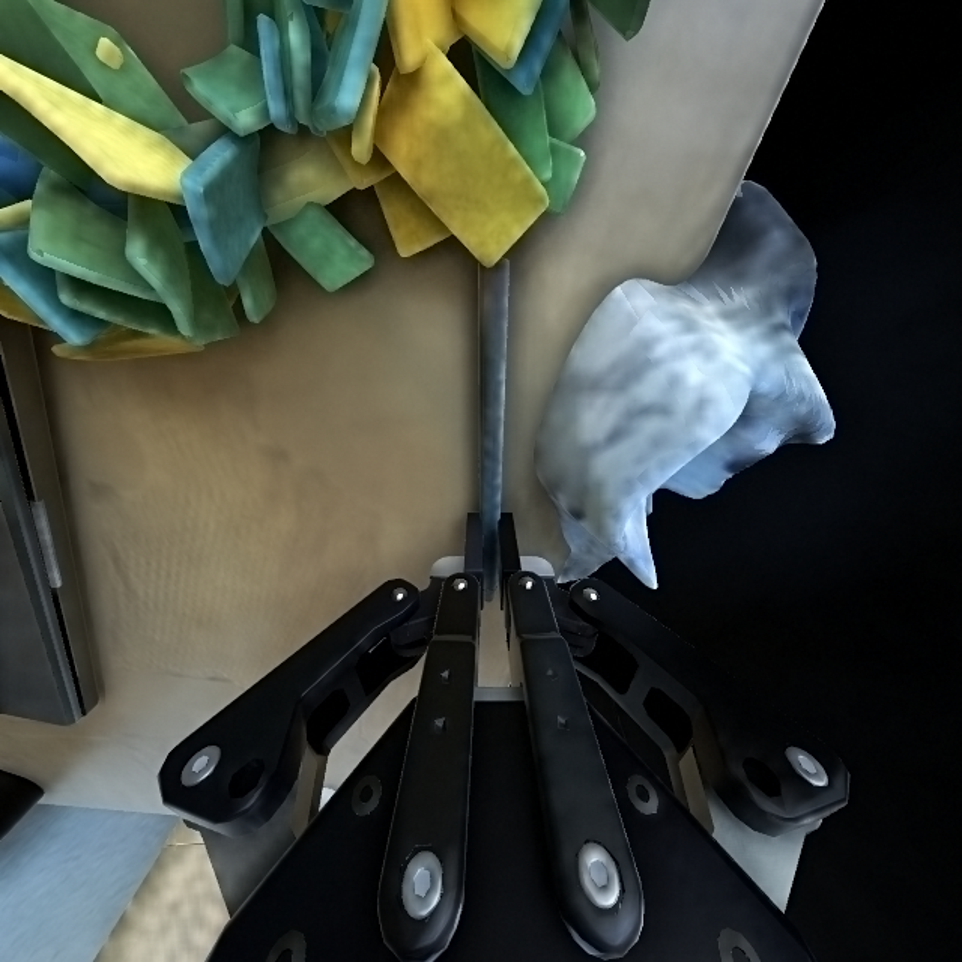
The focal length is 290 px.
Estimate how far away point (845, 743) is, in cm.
8.2
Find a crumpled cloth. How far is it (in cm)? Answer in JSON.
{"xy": [609, 442], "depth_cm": 8.7}
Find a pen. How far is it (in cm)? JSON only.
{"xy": [498, 295], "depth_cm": 8.8}
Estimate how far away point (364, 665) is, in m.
0.09
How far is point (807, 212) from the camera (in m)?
0.10
